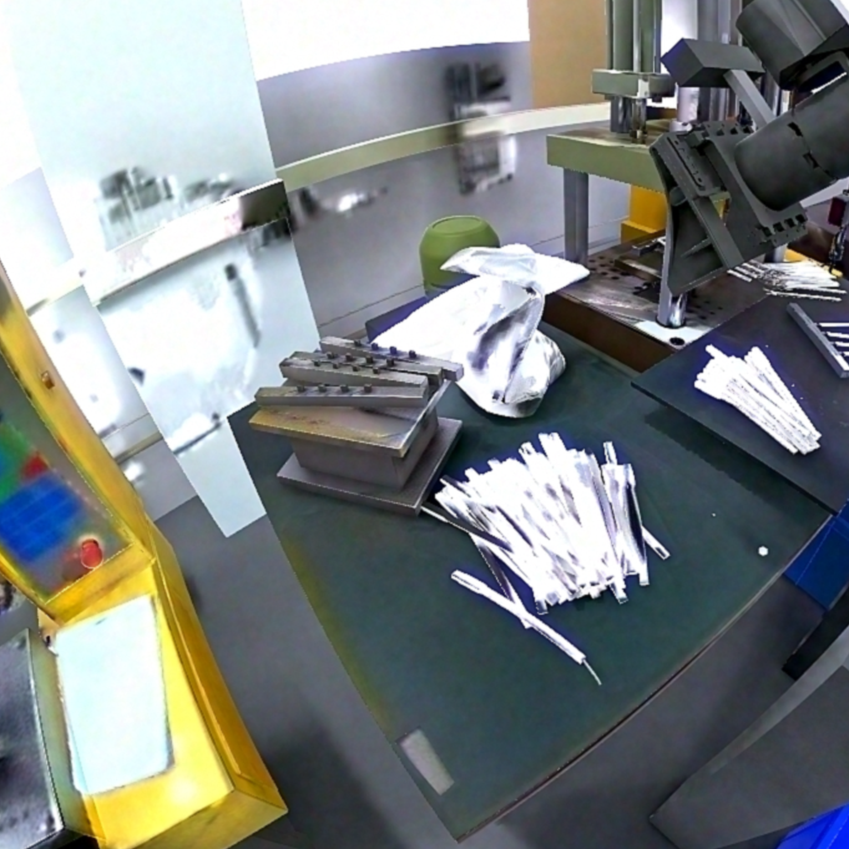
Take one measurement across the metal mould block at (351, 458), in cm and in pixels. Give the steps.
Real size: about 22.9 cm
Opposite edges: (279, 470), (456, 443)
Apparent size = sqrt((456 - 279)^2 + (470 - 443)^2) = 179 px
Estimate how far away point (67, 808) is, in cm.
32.5
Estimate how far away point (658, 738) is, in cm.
118.1
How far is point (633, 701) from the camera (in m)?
0.426
